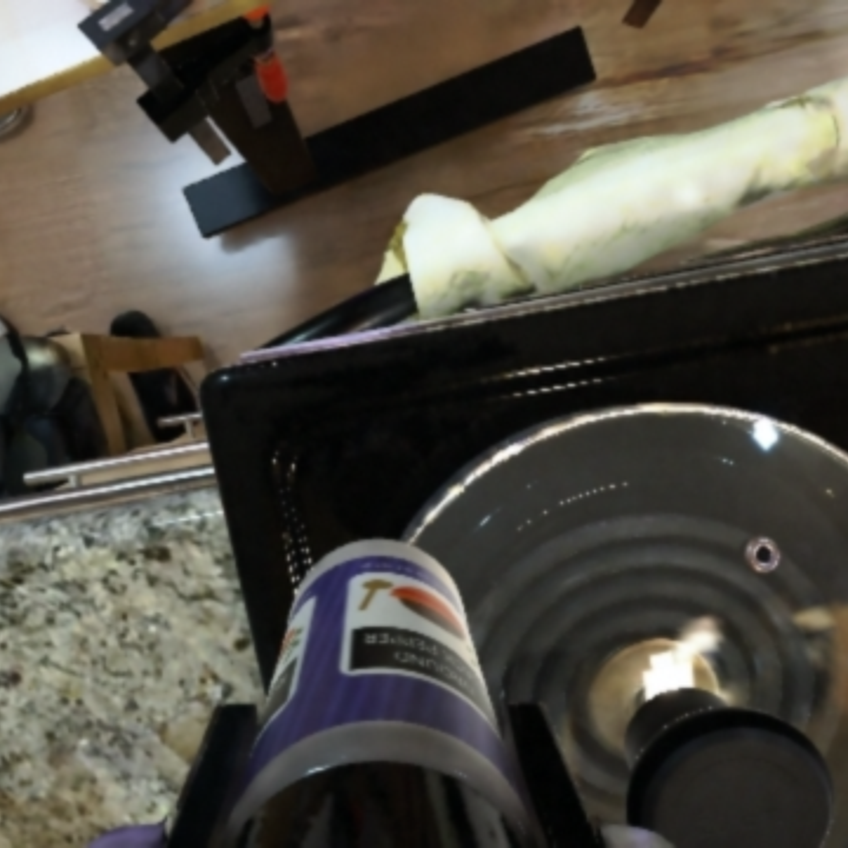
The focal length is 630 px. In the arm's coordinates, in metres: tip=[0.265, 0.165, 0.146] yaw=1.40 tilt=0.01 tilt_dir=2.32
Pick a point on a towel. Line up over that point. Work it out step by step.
Towel: pixel (771, 151)
Where the gripper would land: (380, 616)
Offset right in the picture ≈ 0.169 m
Offset up in the picture ≈ 0.153 m
Picture right, in the arm's axes = (cos(yaw), sin(yaw)) = (cos(1.40), sin(1.40)) = (0.170, 0.985)
Picture up, in the arm's axes = (-sin(yaw), cos(yaw)) = (-0.985, 0.170)
Move = offset right × picture right + offset up × picture up = 0.169 × (0.170, 0.985) + 0.153 × (-0.985, 0.170) = (-0.122, 0.192) m
New position = tip + move = (0.265, 0.165) + (-0.122, 0.192) = (0.143, 0.357) m
Length of the move = √((-0.122)² + 0.192²) = 0.227 m
Lined up already (within 0.02 m)? 0.227 ≥ 0.02, so no
